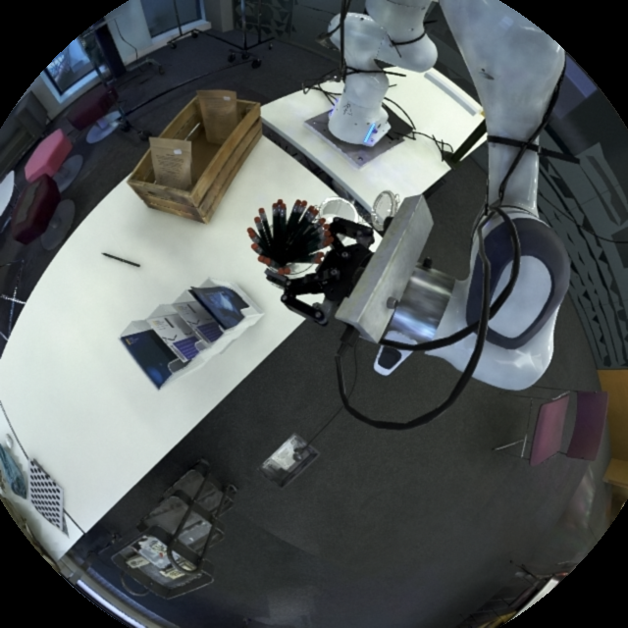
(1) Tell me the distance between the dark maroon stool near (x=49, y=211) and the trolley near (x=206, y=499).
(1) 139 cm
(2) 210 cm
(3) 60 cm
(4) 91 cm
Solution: (2) 210 cm
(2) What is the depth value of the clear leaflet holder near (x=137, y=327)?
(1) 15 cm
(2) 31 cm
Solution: (2) 31 cm
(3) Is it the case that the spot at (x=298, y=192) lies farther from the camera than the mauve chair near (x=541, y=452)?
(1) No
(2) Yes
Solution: (1) No
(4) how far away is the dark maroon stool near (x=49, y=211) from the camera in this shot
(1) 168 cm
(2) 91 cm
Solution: (2) 91 cm
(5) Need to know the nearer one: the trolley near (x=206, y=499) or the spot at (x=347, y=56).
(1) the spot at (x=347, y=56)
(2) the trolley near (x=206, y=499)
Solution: (1) the spot at (x=347, y=56)
